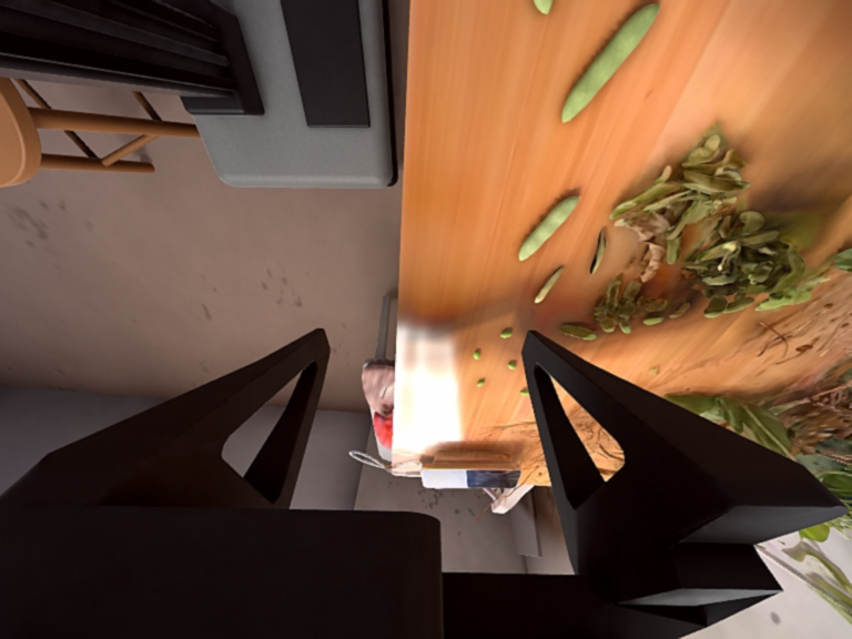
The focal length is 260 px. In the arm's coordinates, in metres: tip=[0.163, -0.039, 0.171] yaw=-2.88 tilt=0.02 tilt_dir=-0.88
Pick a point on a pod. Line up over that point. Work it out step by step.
Pod: pixel (630, 28)
Spot straight below the gripper: (428, 247)
Gap right in the picture ≈ 0.099 m
Gap up in the picture ≈ 0.115 m
Picture right, in the arm's axes = (cos(yaw), sin(yaw)) = (cos(-2.88), sin(-2.88)) = (-0.966, -0.259)
Picture up, in the arm's axes = (-sin(yaw), cos(yaw)) = (0.259, -0.966)
Move = gap right · picture right + gap up · picture up = 0.099 · (-0.966, -0.259) + 0.115 · (0.259, -0.966) = (-0.066, -0.137) m
Goal = tip + move = (0.163, -0.039) + (-0.066, -0.137) = (0.097, -0.176) m
Length of the move = √((-0.066)² + (-0.137)²) = 0.152 m
Lined up before moving (within 0.02 m)? 0.152 ≥ 0.02, so no
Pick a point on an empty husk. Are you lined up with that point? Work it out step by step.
Empty husk: pixel (655, 193)
Spot straight below the gripper: (428, 247)
Gap right in the picture ≈ 0.145 m
Gap up in the picture ≈ 0.042 m
Picture right, in the arm's axes = (cos(yaw), sin(yaw)) = (cos(-2.88), sin(-2.88)) = (-0.966, -0.259)
Picture up, in the arm's axes = (-sin(yaw), cos(yaw)) = (0.259, -0.966)
Move = gap right · picture right + gap up · picture up = 0.145 · (-0.966, -0.259) + 0.042 · (0.259, -0.966) = (-0.129, -0.078) m
Goal = tip + move = (0.163, -0.039) + (-0.129, -0.078) = (0.034, -0.117) m
Length of the move = √((-0.129)² + (-0.078)²) = 0.151 m
Lined up (within 0.02 m)? 0.151 ≥ 0.02, so no
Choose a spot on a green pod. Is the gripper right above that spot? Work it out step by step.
Green pod: pixel (544, 232)
Spot straight below the gripper: (428, 247)
Gap right in the picture ≈ 0.084 m
Gap up in the picture ≈ 0.015 m
Picture right, in the arm's axes = (cos(yaw), sin(yaw)) = (cos(-2.88), sin(-2.88)) = (-0.966, -0.259)
Picture up, in the arm's axes = (-sin(yaw), cos(yaw)) = (0.259, -0.966)
Move = gap right · picture right + gap up · picture up = 0.084 · (-0.966, -0.259) + 0.015 · (0.259, -0.966) = (-0.077, -0.036) m
Goal = tip + move = (0.163, -0.039) + (-0.077, -0.036) = (0.086, -0.075) m
Length of the move = √((-0.077)² + (-0.036)²) = 0.085 m
Lined up (within 0.02 m)? 0.085 ≥ 0.02, so no
